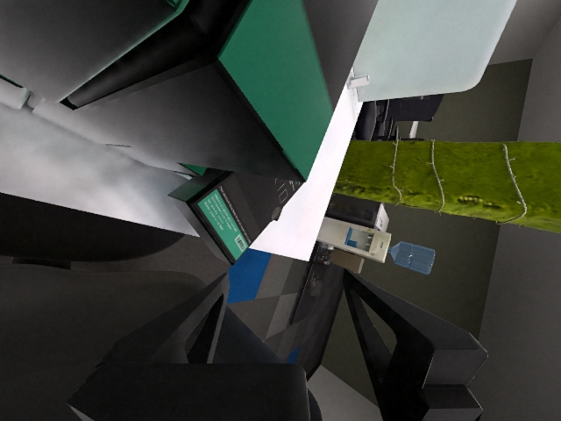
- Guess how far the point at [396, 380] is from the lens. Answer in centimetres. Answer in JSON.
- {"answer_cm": 8.2}
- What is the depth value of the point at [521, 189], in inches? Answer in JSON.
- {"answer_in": 30.6}
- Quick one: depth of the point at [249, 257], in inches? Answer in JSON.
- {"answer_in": 60.1}
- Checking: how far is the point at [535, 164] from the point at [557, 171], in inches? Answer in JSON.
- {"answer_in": 2.6}
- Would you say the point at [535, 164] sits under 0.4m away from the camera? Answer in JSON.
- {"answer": false}
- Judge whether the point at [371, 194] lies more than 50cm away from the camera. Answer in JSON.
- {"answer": true}
